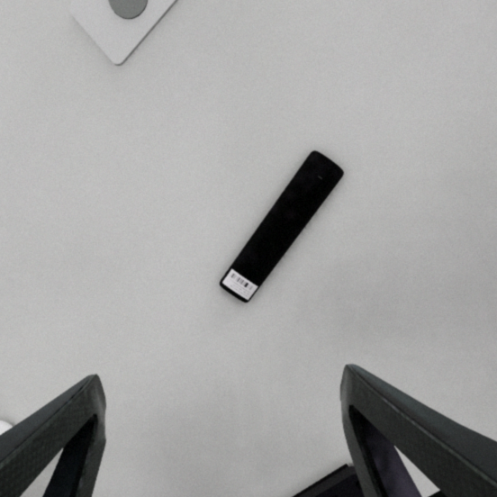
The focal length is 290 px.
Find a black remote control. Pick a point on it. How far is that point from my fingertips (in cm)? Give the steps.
Where the fingertips would meet: at (219, 388), depth ≈ 9.5 cm
Black remote control: at (318, 175), depth ≈ 25.1 cm
Ahead = object depth - fingertip depth = 25.1 - 9.5 = 15.6 cm
Right of the fingertips ≈ 8.9 cm
Down from the fingertips ≈ -12.7 cm
Total distance = sqrt(ahead^2 + right^2 + down^2) = sqrt(15.6^2 + 8.9^2 + (-12.7)^2) = 22.0 cm
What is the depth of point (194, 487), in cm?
35.5
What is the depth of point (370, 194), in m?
0.27
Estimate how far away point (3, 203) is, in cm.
28.8
